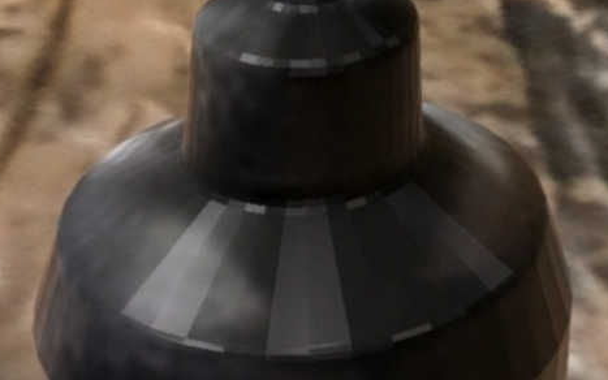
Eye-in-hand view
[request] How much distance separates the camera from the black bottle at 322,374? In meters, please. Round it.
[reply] 0.12 meters
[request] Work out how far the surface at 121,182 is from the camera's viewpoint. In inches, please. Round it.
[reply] 5 inches
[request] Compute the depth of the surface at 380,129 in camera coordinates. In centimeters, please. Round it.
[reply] 12 centimeters
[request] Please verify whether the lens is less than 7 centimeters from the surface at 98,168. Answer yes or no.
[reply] No
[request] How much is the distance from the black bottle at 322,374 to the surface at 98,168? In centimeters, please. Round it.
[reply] 3 centimeters
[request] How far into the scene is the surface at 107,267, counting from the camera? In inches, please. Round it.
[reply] 5 inches
